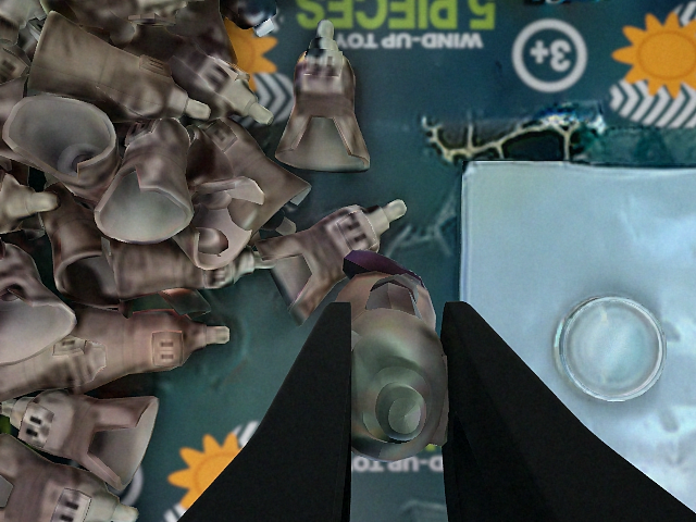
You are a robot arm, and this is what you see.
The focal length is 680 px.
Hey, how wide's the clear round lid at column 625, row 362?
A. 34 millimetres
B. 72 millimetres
A. 34 millimetres
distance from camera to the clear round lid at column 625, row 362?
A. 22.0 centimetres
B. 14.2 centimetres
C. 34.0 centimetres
A. 22.0 centimetres
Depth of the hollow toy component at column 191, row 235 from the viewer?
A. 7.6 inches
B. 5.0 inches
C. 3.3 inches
A. 7.6 inches
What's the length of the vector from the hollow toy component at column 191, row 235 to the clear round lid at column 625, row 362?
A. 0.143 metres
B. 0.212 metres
A. 0.143 metres
